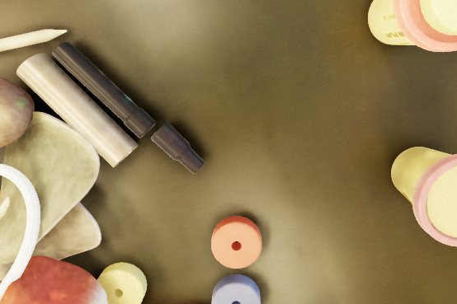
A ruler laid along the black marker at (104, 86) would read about 7.9 cm.
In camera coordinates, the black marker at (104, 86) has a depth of 20.4 cm.
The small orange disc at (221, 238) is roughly 3.6 cm across.
